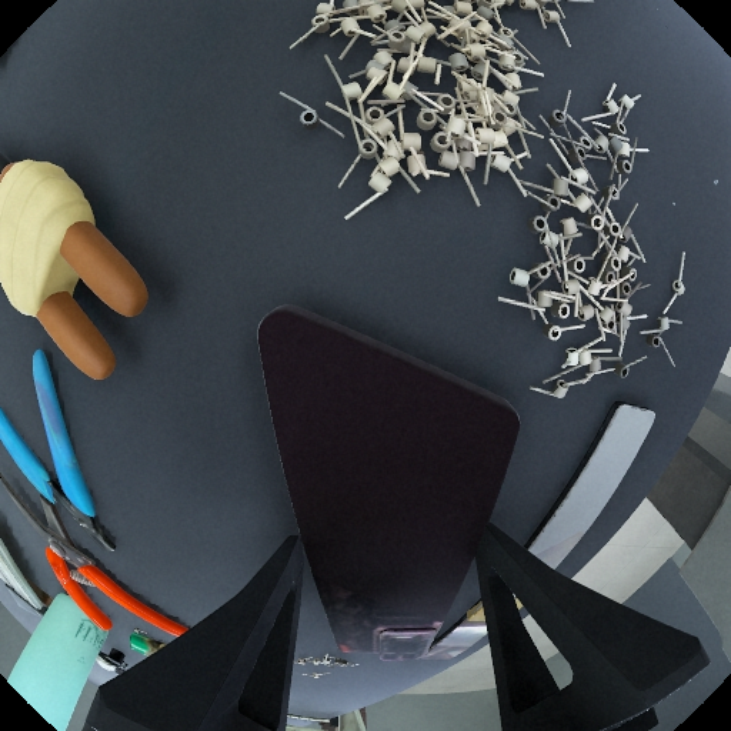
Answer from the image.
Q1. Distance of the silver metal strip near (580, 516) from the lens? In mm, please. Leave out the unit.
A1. 101

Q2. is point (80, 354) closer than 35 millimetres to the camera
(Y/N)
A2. N

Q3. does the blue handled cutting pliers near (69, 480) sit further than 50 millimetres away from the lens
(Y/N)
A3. Y

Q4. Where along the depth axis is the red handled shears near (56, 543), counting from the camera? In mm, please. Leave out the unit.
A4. 111

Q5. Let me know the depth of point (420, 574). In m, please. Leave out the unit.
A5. 0.096

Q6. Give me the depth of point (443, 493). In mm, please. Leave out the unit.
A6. 82

